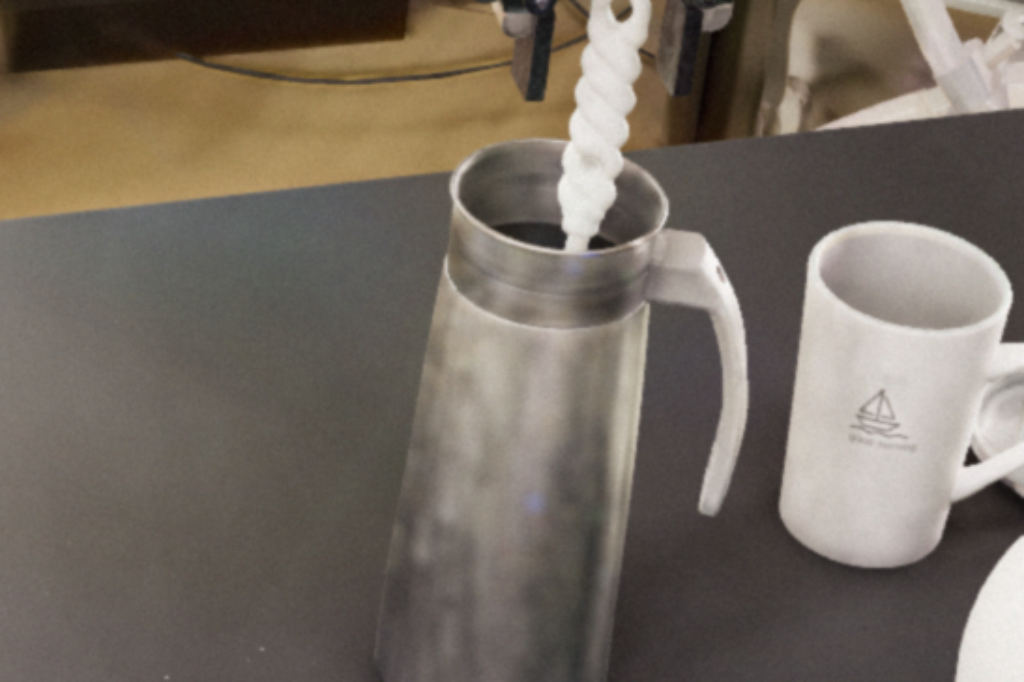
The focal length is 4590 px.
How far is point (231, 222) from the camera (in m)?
2.15
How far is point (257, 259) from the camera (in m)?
2.12
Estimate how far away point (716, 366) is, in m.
2.08
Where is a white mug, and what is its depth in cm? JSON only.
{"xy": [858, 476], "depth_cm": 193.4}
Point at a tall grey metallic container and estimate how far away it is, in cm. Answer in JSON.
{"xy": [450, 639], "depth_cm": 181.3}
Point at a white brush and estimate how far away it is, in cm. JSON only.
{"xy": [607, 118], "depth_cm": 168.1}
